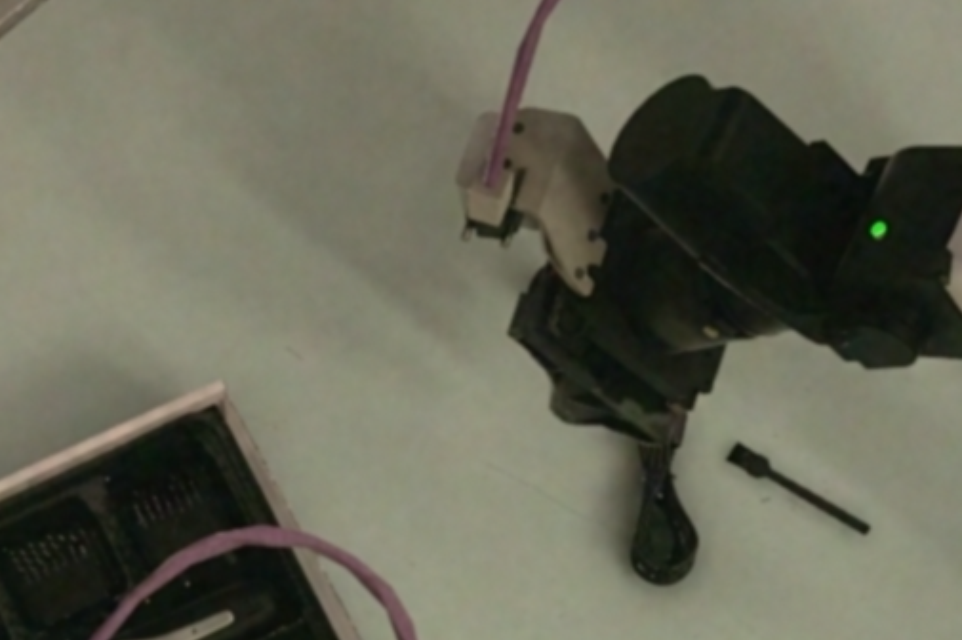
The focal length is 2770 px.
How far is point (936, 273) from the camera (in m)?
1.078
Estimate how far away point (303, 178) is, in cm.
143.2
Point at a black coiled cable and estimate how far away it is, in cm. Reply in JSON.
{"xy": [673, 570], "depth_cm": 134.9}
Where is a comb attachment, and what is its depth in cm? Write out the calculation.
Position in the image: (84, 589)
Edges: (13, 592), (101, 548)
Apparent span = sqrt((101 - 13)^2 + (592 - 548)^2) = 98 px
True span: about 4.6 cm
Distance = focal length * true span / apparent span = 2770 * 4.6 / 98 = 130.0 cm
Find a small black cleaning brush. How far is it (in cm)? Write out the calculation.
Position in the image: (755, 461)
Edges: (731, 449), (865, 535)
Apparent span = sqrt((865 - 731)^2 + (535 - 449)^2) = 159 px
True span: about 8.0 cm
Distance = focal length * true span / apparent span = 2770 * 8.0 / 159 = 139.4 cm
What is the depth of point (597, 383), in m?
1.240
